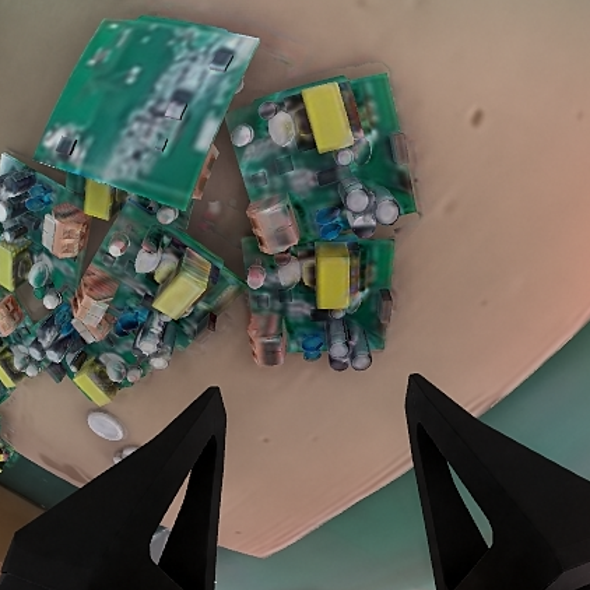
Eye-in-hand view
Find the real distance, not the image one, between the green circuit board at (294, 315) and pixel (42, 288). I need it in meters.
0.095

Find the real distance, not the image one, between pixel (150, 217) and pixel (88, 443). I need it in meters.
0.152

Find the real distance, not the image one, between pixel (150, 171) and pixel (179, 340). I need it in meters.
0.076

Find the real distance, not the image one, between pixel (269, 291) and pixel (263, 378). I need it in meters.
0.042

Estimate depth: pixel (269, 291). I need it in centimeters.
12.9

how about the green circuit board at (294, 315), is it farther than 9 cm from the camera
Yes.

